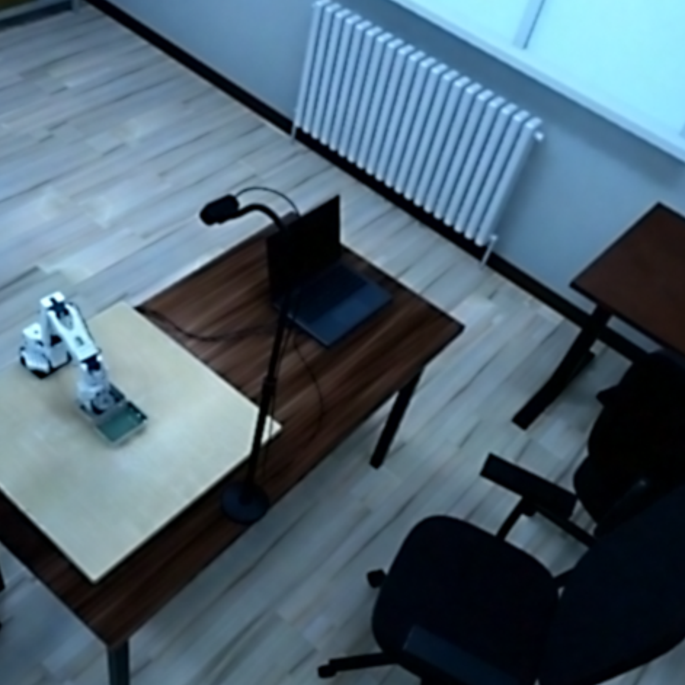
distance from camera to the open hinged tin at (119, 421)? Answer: 189 cm, roughly.
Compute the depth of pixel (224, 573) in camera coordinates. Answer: Around 249 cm.
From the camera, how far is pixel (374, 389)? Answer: About 217 cm from the camera.
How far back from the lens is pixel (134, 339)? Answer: Looks like 209 cm.
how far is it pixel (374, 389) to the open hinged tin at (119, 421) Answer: About 70 cm, straight-line.
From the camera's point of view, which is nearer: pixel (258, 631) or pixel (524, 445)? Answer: Pixel (258, 631), I think.
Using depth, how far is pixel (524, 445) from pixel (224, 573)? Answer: About 133 cm.
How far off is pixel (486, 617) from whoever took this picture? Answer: 206 cm from the camera.
